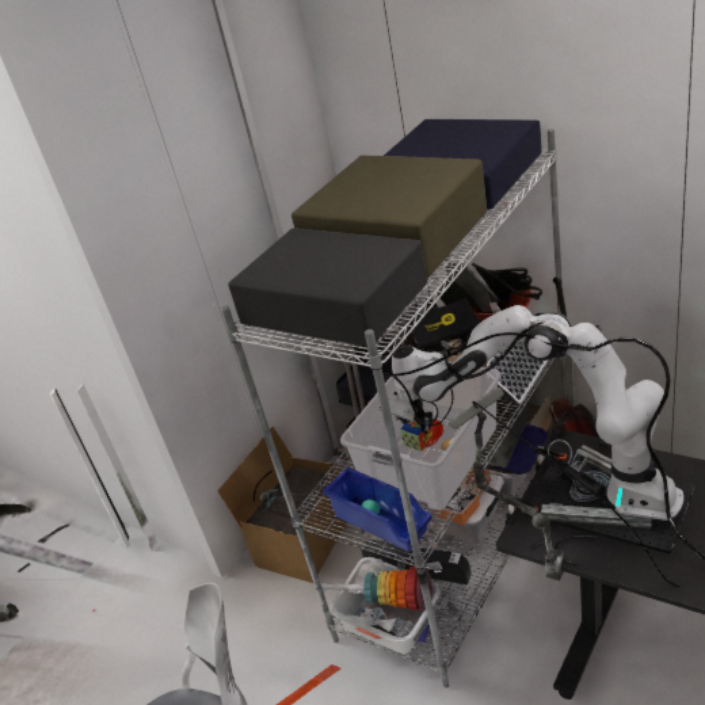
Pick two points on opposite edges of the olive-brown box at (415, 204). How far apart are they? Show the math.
Actual size ~ 49.2 cm
Opposite edges: (337, 174), (473, 226)
Size in pixels = sqrt((473 - 337)**2 + (226 - 174)**2) = 146 px
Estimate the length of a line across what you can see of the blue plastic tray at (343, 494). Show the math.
Actual size ~ 18.4 cm
Opposite edges: (362, 530), (386, 482)
Size in pixels = sqrt((386 - 362)**2 + (530 - 482)**2) = 54 px
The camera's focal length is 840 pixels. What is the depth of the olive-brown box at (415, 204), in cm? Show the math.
Distance from the camera = focal length * actual size / size in pixels = 840 * 49.2 / 146 = 283.1 cm
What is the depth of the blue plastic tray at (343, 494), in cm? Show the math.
Distance from the camera = focal length * actual size / size in pixels = 840 * 18.4 / 54 = 286.2 cm
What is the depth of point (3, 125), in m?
2.754
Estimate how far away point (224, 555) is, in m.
3.807
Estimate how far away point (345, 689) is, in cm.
324.0
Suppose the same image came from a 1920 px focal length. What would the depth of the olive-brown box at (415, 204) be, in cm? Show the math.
Distance from the camera = focal length * actual size / size in pixels = 1920 * 49.2 / 146 = 647.0 cm
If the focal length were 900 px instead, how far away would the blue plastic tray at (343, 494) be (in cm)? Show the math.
Distance from the camera = focal length * actual size / size in pixels = 900 * 18.4 / 54 = 306.7 cm
